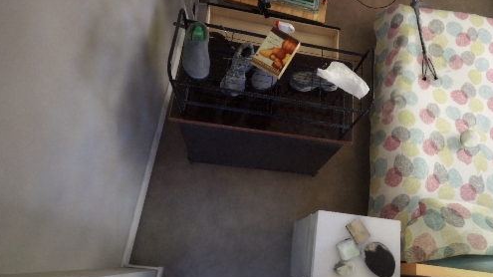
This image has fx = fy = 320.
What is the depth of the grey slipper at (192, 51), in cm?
125.3
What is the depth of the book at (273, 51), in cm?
136.0
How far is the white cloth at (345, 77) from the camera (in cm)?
140.3
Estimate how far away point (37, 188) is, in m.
1.03
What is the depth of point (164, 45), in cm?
211.7
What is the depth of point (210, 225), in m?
2.17
